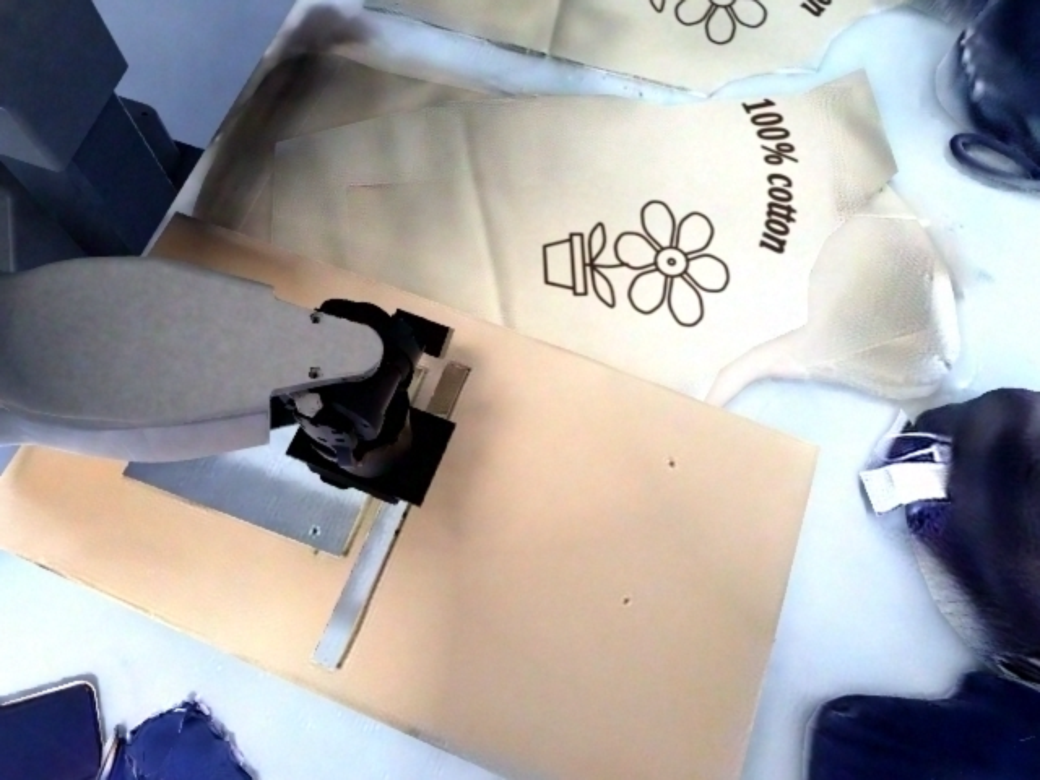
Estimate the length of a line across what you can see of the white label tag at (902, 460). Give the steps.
Real size ≈ 7.4 cm
Opposite edges: (866, 467), (950, 451)
Size in the image = √((950 − 866)² + (467 − 451)²) = 86 px
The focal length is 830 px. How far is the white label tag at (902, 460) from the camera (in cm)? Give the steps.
Distance from the camera = focal length × real size / size in the image = 830 × 7.4 / 86 = 71.4 cm
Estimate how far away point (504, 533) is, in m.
0.664
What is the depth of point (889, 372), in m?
0.780
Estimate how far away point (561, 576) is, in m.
0.654
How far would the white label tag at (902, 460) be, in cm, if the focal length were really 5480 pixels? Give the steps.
Distance from the camera = focal length × real size / size in the image = 5480 × 7.4 / 86 = 471.5 cm
